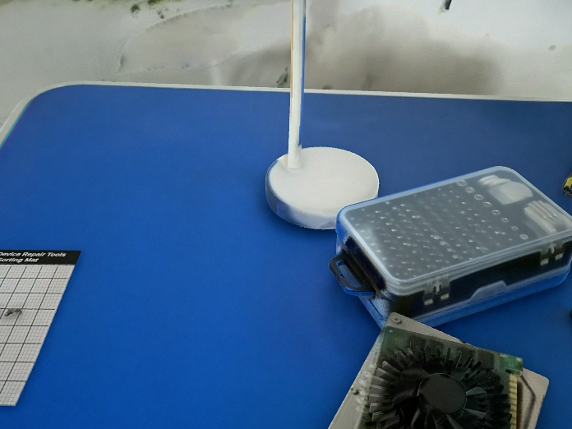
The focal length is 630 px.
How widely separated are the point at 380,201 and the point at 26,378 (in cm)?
26.8

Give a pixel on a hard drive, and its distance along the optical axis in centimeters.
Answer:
(343, 426), 34.7 centimeters

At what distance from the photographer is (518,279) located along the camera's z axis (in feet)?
1.451

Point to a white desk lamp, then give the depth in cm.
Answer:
[321,183], 53.1 cm

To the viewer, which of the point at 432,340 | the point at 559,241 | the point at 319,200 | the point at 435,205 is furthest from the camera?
the point at 319,200

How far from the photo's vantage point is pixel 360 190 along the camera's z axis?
52.4 centimetres

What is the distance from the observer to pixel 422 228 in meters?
0.443

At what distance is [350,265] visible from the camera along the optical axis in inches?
17.45

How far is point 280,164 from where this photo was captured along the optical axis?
554mm

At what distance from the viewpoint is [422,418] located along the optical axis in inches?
13.58

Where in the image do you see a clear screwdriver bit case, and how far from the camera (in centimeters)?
[420,237], 43.5 centimeters

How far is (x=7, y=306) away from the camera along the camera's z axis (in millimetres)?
450

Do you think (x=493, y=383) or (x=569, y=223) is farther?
(x=569, y=223)

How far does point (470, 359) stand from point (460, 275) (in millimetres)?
63

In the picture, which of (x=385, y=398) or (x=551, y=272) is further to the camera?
(x=551, y=272)

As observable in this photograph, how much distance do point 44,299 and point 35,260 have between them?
0.045 meters

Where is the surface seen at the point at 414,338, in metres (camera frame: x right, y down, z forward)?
(0.080, 0.077, 0.391)

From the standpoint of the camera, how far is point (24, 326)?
0.435 m

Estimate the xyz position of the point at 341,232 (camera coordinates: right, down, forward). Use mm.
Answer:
(40, 13, 451)

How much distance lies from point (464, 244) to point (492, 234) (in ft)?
0.079
